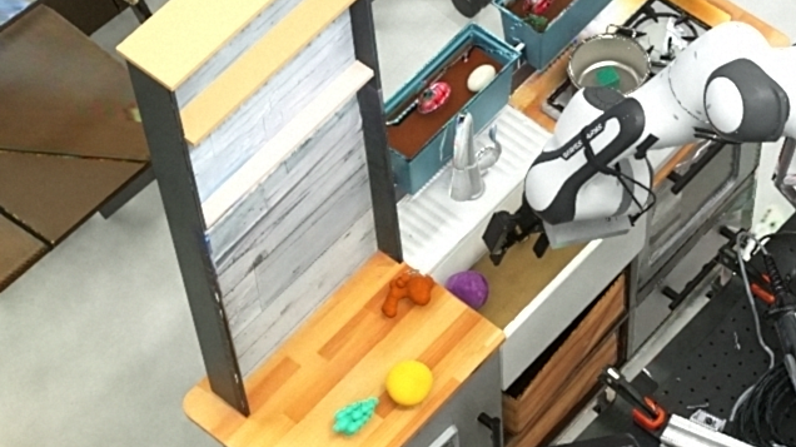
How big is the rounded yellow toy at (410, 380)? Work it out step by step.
True span ≈ 6.5 cm
Edges: (393, 398), (425, 366)
Span in the image = √((425 - 393)² + (398 - 366)²) = 45 px
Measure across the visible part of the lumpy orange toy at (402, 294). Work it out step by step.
True span ≈ 8.2 cm
Edges: (383, 304), (432, 279)
Span in the image = √((432 - 383)² + (304 - 279)²) = 55 px
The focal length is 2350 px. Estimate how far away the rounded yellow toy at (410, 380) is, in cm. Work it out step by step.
Depth = focal length · true span / span in the image = 2350 · 6.5 / 45 = 339.4 cm
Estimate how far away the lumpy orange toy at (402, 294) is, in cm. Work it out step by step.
Depth = focal length · true span / span in the image = 2350 · 8.2 / 55 = 350.4 cm
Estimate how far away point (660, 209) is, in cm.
375.8
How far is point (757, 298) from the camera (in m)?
3.299
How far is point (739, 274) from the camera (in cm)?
330.9
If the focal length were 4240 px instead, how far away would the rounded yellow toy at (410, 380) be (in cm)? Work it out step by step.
Depth = focal length · true span / span in the image = 4240 · 6.5 / 45 = 612.4 cm
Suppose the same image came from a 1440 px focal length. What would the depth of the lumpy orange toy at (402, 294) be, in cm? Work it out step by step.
Depth = focal length · true span / span in the image = 1440 · 8.2 / 55 = 214.7 cm
